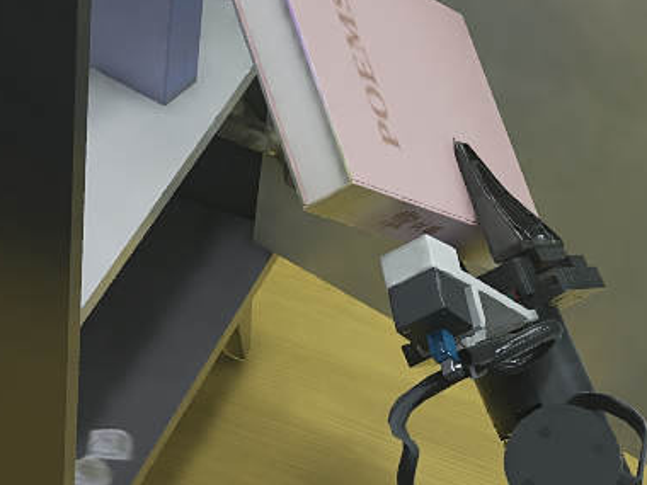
I'm wondering how far point [411, 477] is from the pink book at [400, 53].
Answer:
23.8 cm
I'm wondering how far point [0, 123] is from point [326, 26].
Answer:
17.6 cm
I'm wondering how far point [641, 397] is from point [252, 128].
Answer:
33.1 cm
I'm wondering how far point [630, 365] is from point [606, 409].
Answer:
35.9 cm
Need depth of the pink book at [400, 53] from the camera.
Answer:
117.8 cm
Give me the depth of point [0, 123].
Answer:
113.4 cm
Looking at this photo, what's the depth of point [630, 365]?
Answer:
146.6 cm
